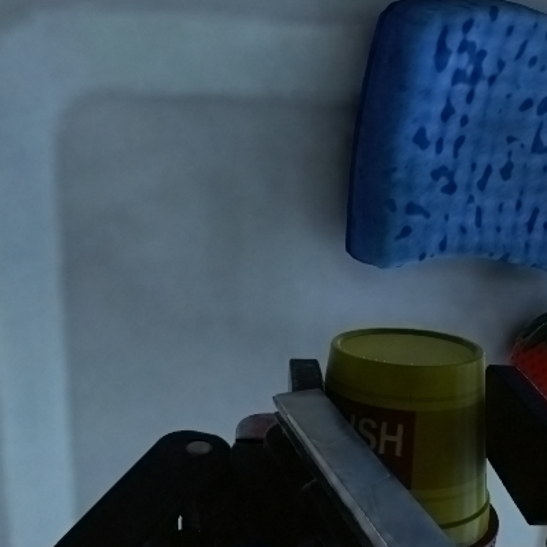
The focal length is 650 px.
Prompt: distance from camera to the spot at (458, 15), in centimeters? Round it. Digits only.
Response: 16

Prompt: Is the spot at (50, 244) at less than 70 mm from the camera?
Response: no

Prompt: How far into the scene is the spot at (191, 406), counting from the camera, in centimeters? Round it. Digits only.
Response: 20

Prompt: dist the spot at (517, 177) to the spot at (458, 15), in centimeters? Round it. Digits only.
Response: 5

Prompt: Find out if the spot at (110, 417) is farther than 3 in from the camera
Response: yes

